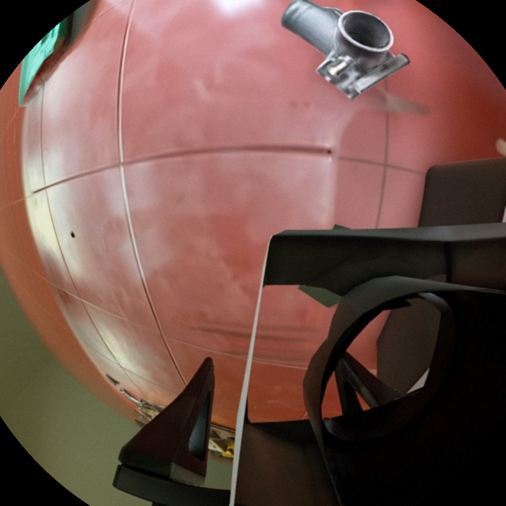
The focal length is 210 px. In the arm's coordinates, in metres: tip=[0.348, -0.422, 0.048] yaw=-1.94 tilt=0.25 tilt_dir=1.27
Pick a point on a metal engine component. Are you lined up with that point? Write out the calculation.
Metal engine component: pixel (365, 55)
Where the gripper would land: (294, 263)
Error right in the image ≈ 0.040 m
Error up in the image ≈ 0.177 m
Image right, in the arm's axes = (cos(yaw), sin(yaw)) = (cos(-1.94), sin(-1.94)) = (-0.361, -0.933)
Image up, in the arm's axes = (-sin(yaw), cos(yaw)) = (0.933, -0.361)
Move = error right × image right + error up × image up = 0.040 × (-0.361, -0.933) + 0.177 × (0.933, -0.361) = (0.151, -0.101) m
New position = tip + move = (0.348, -0.422) + (0.151, -0.101) = (0.499, -0.523) m
Distance to move = √(0.151² + (-0.101)²) = 0.182 m
Lined up (within 0.02 m)? 0.182 ≥ 0.02, so no
